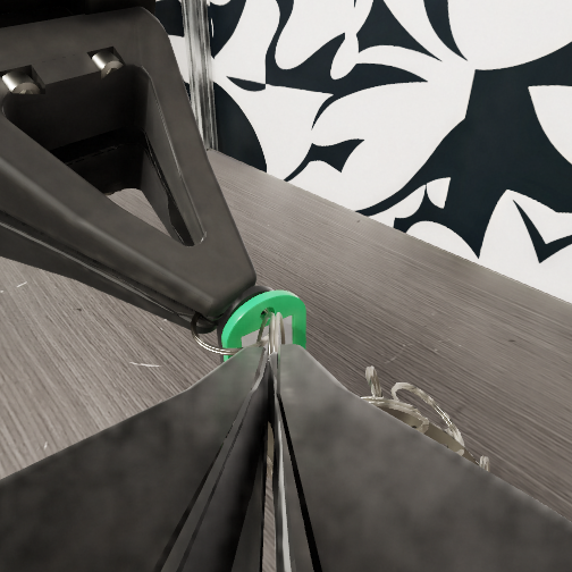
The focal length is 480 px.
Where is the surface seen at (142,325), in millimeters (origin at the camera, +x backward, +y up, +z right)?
(-404, -33, -122)

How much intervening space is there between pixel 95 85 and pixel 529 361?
1.170 feet

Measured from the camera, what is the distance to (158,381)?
34.6cm

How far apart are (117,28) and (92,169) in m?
0.037

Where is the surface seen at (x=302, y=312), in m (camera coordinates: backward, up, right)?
(-0.116, -0.006, 0.004)

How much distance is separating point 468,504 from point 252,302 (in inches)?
3.14

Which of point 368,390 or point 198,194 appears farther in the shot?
point 368,390

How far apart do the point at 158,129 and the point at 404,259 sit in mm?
410

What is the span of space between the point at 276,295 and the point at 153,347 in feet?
0.964

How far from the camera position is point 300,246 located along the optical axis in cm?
52.2

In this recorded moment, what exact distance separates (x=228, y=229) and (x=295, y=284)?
34.5 centimetres

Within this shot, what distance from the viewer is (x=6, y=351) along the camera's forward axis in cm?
37.6

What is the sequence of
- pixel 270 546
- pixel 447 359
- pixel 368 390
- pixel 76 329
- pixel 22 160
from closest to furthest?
pixel 22 160
pixel 270 546
pixel 368 390
pixel 447 359
pixel 76 329

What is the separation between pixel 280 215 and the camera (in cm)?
59.4

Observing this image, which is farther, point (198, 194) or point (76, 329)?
point (76, 329)

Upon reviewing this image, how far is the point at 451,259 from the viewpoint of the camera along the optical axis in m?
0.503

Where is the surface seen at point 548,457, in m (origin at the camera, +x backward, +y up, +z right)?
(-0.290, -0.105, 0.160)

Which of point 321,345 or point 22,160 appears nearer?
point 22,160

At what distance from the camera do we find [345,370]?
0.355m

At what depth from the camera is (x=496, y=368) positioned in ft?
1.171

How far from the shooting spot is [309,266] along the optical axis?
0.486 meters

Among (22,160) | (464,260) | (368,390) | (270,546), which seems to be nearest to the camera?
(22,160)

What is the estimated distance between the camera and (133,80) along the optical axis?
0.120m
